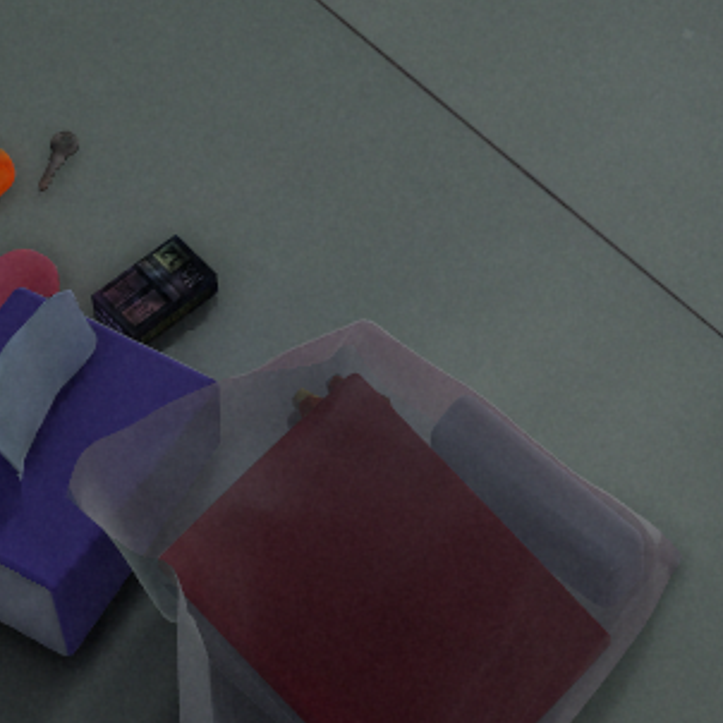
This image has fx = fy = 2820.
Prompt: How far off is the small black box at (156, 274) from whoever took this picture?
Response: About 124 centimetres from the camera.

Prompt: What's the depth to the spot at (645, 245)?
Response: It's 127 centimetres away.

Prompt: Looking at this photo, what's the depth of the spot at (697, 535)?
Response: Looks like 120 centimetres.

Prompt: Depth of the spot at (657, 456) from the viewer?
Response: About 122 centimetres from the camera.

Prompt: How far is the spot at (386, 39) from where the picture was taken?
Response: Somewhere near 132 centimetres.

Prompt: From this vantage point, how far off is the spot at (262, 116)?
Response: I'd estimate 130 centimetres.

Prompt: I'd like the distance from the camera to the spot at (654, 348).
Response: Looks like 124 centimetres.

